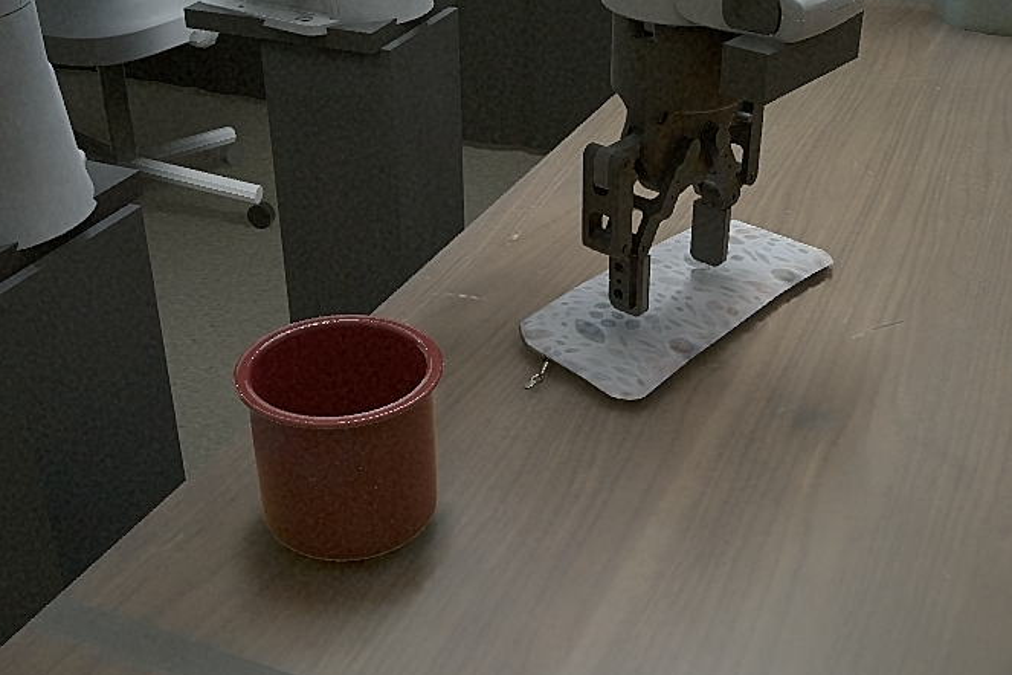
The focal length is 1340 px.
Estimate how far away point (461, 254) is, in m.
0.85
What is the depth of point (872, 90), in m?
1.10
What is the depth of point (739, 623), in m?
0.56
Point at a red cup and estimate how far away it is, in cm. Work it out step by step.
Position in the image: (364, 487)
Endpoints: (338, 314), (338, 560)
Apparent size = 560 - 314 = 246 px
True size: about 11.3 cm
Distance from the camera = focal length * true size / apparent size = 1340 * 11.3 / 246 = 61.6 cm
